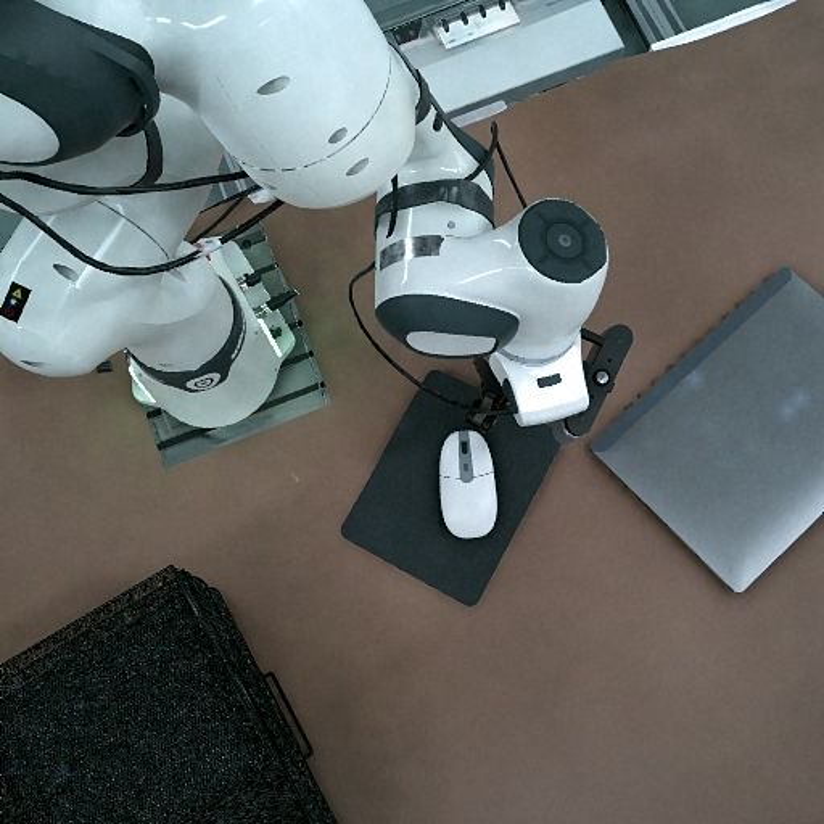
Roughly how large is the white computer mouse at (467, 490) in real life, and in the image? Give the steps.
True size ≈ 11.1 cm
Edge pixels: (464, 431), (471, 537)
Size in pixels = √((471 − 464)² + (537 − 431)²) = 106 px
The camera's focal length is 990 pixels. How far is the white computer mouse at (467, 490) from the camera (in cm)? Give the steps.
Depth = focal length × true size ÷ size in pixels = 990 × 11.1 ÷ 106 = 103.7 cm
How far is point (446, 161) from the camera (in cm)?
76.8
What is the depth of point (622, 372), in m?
1.082
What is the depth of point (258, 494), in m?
1.071
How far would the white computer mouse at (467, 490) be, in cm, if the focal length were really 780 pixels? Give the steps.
Depth = focal length × true size ÷ size in pixels = 780 × 11.1 ÷ 106 = 81.7 cm
